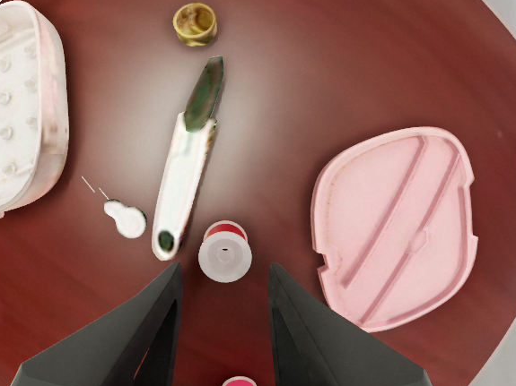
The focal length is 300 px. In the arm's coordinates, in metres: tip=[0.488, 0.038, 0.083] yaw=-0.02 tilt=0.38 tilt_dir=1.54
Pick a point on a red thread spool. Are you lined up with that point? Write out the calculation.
Red thread spool: pixel (224, 233)
Where the gripper would land: (225, 263)
Gap right in the picture ≈ 0.000 m
Gap up in the picture ≈ 0.015 m
Picture right, in the arm's axes = (cos(yaw), sin(yaw)) = (cos(-0.02), sin(-0.02)) = (1.000, -0.020)
Picture up, in the arm's axes = (-sin(yaw), cos(yaw)) = (0.020, 1.000)
Move = gap right · picture right + gap up · picture up = 0.000 · (1.000, -0.020) + 0.015 · (0.020, 1.000) = (0.000, 0.015) m
Target = tip + move = (0.488, 0.038) + (0.000, 0.015) = (0.488, 0.053) m
Length of the move = √(0.000² + 0.015²) = 0.015 m
Lined up (within 0.02 m)? 0.015 < 0.02, so yes
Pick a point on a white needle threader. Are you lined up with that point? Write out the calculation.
White needle threader: pixel (133, 217)
Where the gripper would land: (225, 263)
Gap right in the picture ≈ -0.047 m
Gap up in the picture ≈ 0.017 m
Picture right, in the arm's axes = (cos(yaw), sin(yaw)) = (cos(-0.02), sin(-0.02)) = (1.000, -0.020)
Picture up, in the arm's axes = (-sin(yaw), cos(yaw)) = (0.020, 1.000)
Move = gap right · picture right + gap up · picture up = -0.047 · (1.000, -0.020) + 0.017 · (0.020, 1.000) = (-0.047, 0.018) m
Target = tip + move = (0.488, 0.038) + (-0.047, 0.018) = (0.441, 0.056) m
Length of the move = √((-0.047)² + 0.018²) = 0.050 m
Lined up (within 0.02 m)? 0.050 ≥ 0.02, so no
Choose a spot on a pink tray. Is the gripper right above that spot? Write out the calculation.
Pink tray: pixel (371, 242)
Where the gripper would land: (225, 263)
Gap right in the picture ≈ 0.080 m
Gap up in the picture ≈ 0.005 m
Picture right, in the arm's axes = (cos(yaw), sin(yaw)) = (cos(-0.02), sin(-0.02)) = (1.000, -0.020)
Picture up, in the arm's axes = (-sin(yaw), cos(yaw)) = (0.020, 1.000)
Move = gap right · picture right + gap up · picture up = 0.080 · (1.000, -0.020) + 0.005 · (0.020, 1.000) = (0.080, 0.003) m
Target = tip + move = (0.488, 0.038) + (0.080, 0.003) = (0.568, 0.041) m
Length of the move = √(0.080² + 0.003²) = 0.080 m
Lined up (within 0.02 m)? 0.080 ≥ 0.02, so no
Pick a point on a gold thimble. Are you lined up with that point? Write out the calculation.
Gold thimble: pixel (191, 15)
Where the gripper would land: (225, 263)
Gap right in the picture ≈ -0.019 m
Gap up in the picture ≈ 0.126 m
Picture right, in the arm's axes = (cos(yaw), sin(yaw)) = (cos(-0.02), sin(-0.02)) = (1.000, -0.020)
Picture up, in the arm's axes = (-sin(yaw), cos(yaw)) = (0.020, 1.000)
Move = gap right · picture right + gap up · picture up = -0.019 · (1.000, -0.020) + 0.126 · (0.020, 1.000) = (-0.016, 0.126) m
Target = tip + move = (0.488, 0.038) + (-0.016, 0.126) = (0.472, 0.164) m
Length of the move = √((-0.016)² + 0.126²) = 0.127 m
Lined up (within 0.02 m)? 0.127 ≥ 0.02, so no
